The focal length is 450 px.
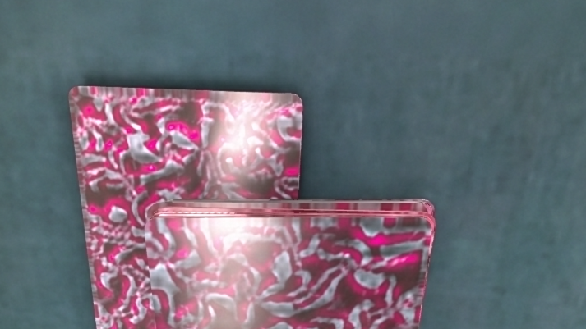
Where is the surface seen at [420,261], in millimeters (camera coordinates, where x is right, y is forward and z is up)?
(26, 94, -20)

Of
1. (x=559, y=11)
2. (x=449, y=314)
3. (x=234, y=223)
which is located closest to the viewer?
(x=234, y=223)

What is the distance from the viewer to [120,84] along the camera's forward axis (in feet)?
0.38

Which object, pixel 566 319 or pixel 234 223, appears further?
pixel 566 319

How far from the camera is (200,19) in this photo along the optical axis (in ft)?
0.37

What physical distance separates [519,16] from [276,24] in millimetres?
59

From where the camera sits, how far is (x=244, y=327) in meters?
0.10

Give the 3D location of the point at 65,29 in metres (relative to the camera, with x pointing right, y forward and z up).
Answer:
(-0.057, 0.112, 0.034)

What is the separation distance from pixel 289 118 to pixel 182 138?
0.091 feet

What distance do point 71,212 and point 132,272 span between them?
0.083ft

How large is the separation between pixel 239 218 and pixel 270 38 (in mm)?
49

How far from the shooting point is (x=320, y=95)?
11.8 cm

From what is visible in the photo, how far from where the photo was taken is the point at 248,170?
116mm

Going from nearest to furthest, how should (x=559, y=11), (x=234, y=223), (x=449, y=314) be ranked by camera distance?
(x=234, y=223) < (x=559, y=11) < (x=449, y=314)

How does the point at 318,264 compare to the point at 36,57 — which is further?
the point at 36,57

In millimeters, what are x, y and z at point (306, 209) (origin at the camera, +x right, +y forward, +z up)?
(3, 91, -9)

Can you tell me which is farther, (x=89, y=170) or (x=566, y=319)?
(x=566, y=319)

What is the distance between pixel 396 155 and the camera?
0.12 m

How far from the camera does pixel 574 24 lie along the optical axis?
0.374ft

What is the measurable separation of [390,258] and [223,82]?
60 mm

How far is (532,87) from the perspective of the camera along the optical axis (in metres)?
0.12

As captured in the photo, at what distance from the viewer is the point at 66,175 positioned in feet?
0.41
